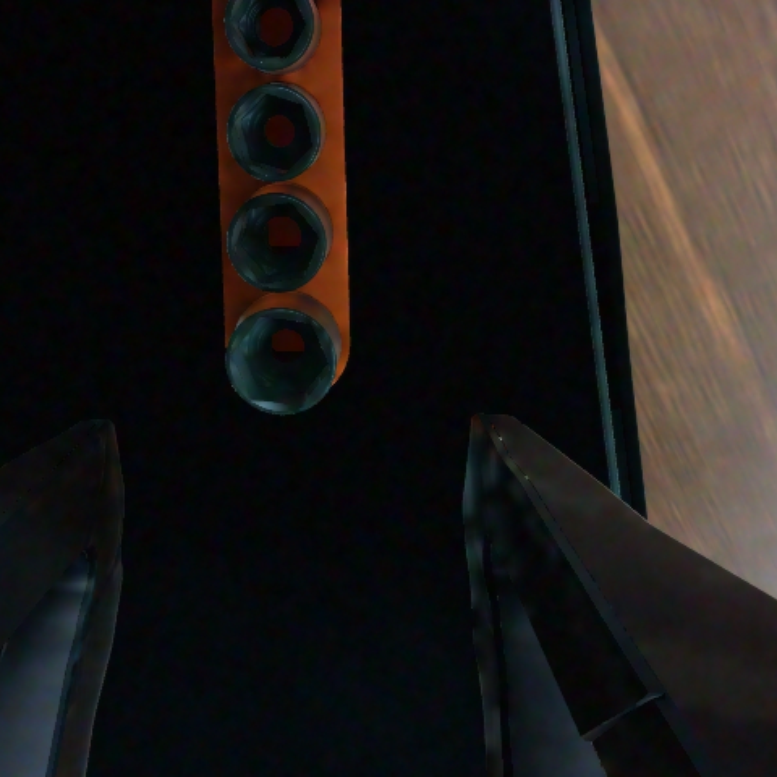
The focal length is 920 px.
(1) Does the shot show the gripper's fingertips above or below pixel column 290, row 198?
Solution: below
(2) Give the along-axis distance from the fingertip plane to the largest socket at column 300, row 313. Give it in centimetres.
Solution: approx. 2.5 centimetres
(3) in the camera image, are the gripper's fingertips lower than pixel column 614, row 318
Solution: yes
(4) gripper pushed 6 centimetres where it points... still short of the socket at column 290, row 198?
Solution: no
